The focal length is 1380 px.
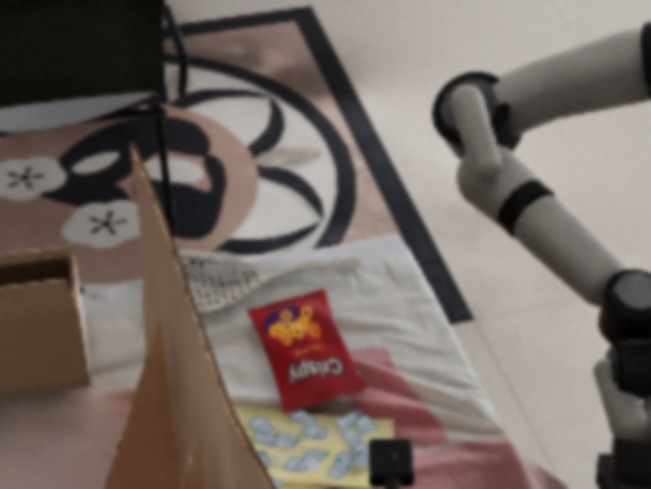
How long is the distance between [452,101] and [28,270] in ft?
2.181

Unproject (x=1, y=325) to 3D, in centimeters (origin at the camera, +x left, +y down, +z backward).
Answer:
(40.2, 10.0, -173.9)

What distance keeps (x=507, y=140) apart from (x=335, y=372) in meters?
0.472

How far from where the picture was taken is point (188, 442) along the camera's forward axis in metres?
1.565

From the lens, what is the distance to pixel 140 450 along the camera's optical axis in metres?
1.620

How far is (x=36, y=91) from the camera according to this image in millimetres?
2485

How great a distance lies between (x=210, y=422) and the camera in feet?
4.475

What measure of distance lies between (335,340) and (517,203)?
51.2 centimetres

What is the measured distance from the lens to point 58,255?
1.823 meters

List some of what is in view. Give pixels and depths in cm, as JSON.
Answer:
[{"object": "light grey slotted strainer", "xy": [208, 288], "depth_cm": 197.8}, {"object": "open cardboard box", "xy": [21, 325], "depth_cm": 174.6}, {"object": "red snack packet", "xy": [303, 343], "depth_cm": 184.7}]

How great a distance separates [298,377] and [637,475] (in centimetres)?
60.1

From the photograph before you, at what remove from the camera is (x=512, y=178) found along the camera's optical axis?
1.426 m

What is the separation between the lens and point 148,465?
5.380ft

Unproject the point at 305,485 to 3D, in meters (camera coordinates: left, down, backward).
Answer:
(0.024, 0.295, -1.705)

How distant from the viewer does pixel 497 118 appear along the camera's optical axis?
4.787 feet
